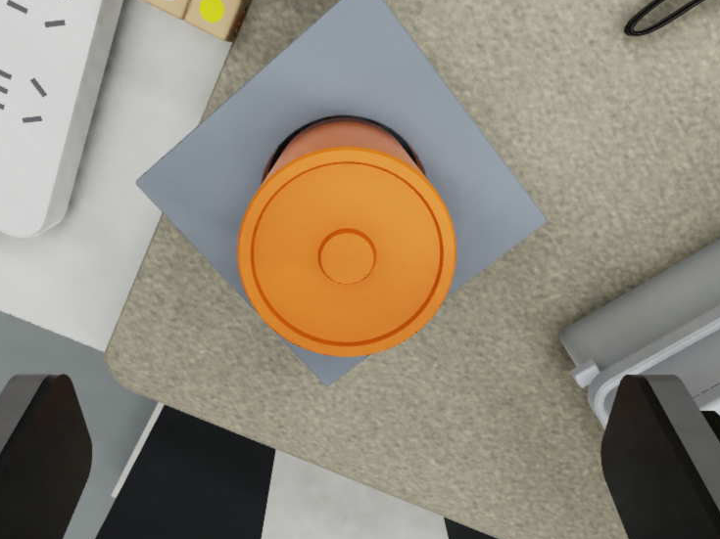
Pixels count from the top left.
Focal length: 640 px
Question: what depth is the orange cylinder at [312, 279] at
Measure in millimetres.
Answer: 144mm

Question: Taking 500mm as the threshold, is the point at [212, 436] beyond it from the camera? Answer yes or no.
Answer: yes

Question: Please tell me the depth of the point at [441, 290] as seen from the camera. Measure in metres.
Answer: 0.144m

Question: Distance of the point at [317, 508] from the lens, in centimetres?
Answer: 116.8cm

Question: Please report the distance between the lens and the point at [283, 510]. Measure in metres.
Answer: 1.167m

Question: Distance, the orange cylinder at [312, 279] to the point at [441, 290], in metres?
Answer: 0.029m

